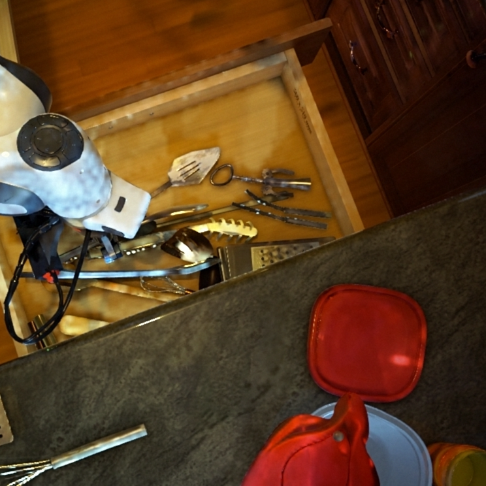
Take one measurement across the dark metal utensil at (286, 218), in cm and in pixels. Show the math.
Physical size ≈ 16.3 cm
Opposite edges: (234, 206), (327, 228)
Size in the image = √((327 - 234)² + (228 - 206)²) = 96 px
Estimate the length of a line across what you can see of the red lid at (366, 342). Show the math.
Physical size ≈ 16.5 cm
Opposite edges: (308, 335), (425, 351)
Size in the image = √((425 - 308)² + (351 - 335)²) = 118 px
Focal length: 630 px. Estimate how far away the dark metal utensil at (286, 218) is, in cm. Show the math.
Depth = focal length · physical size / size in the image = 630 · 16.3 / 96 = 107.0 cm
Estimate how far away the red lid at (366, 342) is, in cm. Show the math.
Depth = focal length · physical size / size in the image = 630 · 16.5 / 118 = 88.1 cm
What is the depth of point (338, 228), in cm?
108.5
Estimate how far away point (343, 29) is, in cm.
172.8
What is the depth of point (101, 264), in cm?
108.0
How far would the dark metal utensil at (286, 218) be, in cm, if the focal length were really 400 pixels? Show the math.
Depth = focal length · physical size / size in the image = 400 · 16.3 / 96 = 67.9 cm
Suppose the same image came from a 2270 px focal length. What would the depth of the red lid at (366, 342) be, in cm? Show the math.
Depth = focal length · physical size / size in the image = 2270 · 16.5 / 118 = 317.4 cm
